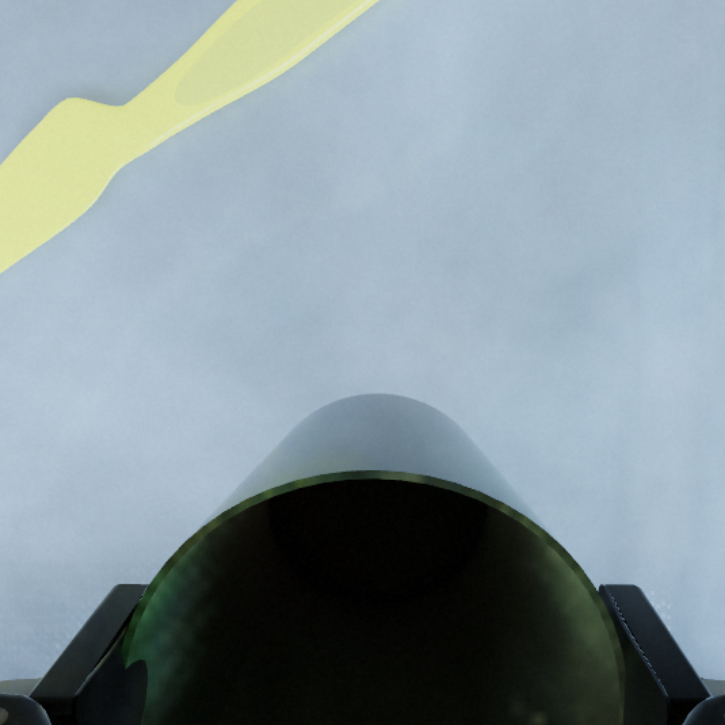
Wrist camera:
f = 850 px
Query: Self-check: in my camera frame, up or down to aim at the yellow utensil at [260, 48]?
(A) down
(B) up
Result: B
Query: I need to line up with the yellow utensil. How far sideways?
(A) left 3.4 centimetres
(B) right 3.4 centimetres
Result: A
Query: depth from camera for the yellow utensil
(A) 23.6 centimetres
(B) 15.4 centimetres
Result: A
